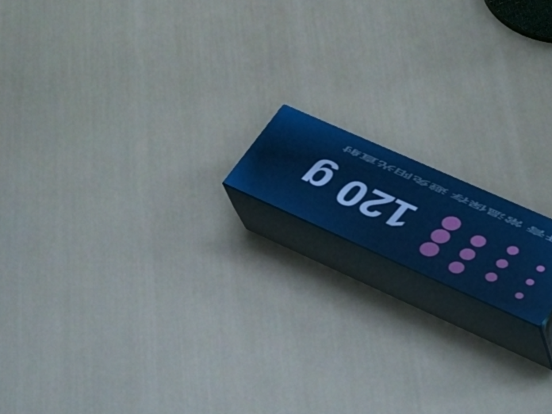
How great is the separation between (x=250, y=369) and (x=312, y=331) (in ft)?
0.12

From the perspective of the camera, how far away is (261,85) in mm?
806

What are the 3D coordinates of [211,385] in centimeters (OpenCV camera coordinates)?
(-2.9, 7.9, 69.7)

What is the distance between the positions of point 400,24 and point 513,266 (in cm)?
18.8

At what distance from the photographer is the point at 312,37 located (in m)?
0.83

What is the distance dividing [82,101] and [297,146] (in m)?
0.13

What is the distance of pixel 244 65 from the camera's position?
2.671 ft

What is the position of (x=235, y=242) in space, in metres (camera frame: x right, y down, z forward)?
(-0.019, 0.017, 0.745)

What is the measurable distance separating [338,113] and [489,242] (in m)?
0.13

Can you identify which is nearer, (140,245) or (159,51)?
(140,245)

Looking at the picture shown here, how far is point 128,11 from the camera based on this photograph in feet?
2.74

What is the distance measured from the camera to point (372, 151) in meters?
0.73

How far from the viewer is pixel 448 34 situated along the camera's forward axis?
830mm

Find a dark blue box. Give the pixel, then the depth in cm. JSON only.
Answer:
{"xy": [340, 227], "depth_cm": 70.8}

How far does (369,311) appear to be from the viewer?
0.72m

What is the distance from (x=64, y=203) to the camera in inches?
29.81

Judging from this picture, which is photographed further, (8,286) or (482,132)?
(482,132)

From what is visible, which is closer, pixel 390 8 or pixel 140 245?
pixel 140 245
